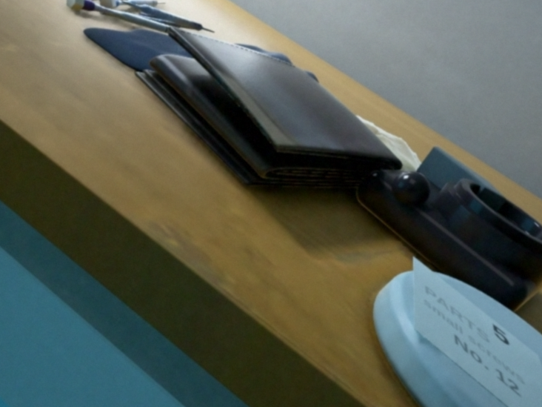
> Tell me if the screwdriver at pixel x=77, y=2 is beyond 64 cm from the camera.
No.
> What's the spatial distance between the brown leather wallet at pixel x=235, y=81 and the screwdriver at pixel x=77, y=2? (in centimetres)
13.2 cm.
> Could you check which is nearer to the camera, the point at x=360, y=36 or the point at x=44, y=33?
The point at x=44, y=33.
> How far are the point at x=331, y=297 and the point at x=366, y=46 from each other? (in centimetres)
49.4 cm.
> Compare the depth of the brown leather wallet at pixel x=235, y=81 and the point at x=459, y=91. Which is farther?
The point at x=459, y=91.
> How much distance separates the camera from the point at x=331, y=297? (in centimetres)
18.4 cm.
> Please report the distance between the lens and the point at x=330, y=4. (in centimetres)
62.5 cm.
